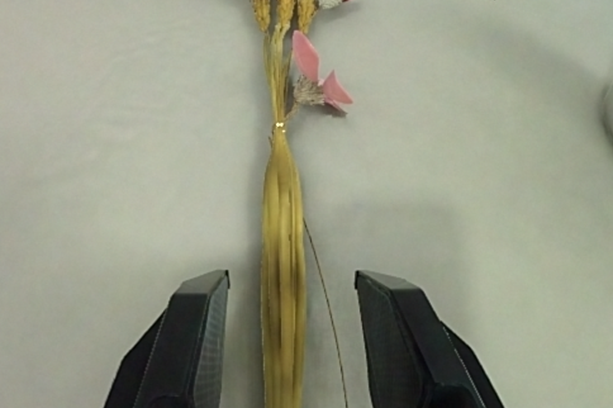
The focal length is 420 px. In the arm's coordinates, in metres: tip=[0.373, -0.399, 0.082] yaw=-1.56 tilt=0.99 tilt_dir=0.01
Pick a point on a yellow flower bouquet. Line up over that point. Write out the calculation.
Yellow flower bouquet: at (291, 293)
Going straight down, the gripper lands at: (292, 291)
Offset right in the picture ≈ 0.000 m
Offset up in the picture ≈ -0.001 m
Picture right, in the arm's axes = (cos(yaw), sin(yaw)) = (cos(-1.56), sin(-1.56)) = (0.011, -1.000)
Picture up, in the arm's axes = (-sin(yaw), cos(yaw)) = (1.000, 0.011)
Move = offset right × picture right + offset up × picture up = 0.000 × (0.011, -1.000) + (-0.001) × (1.000, 0.011) = (-0.001, 0.000) m
Goal = tip + move = (0.373, -0.399) + (-0.001, 0.000) = (0.372, -0.399) m
Length of the move = √((-0.001)² + 0.000²) = 0.001 m
Already lined up (within 0.02 m)? 0.001 < 0.02, so yes
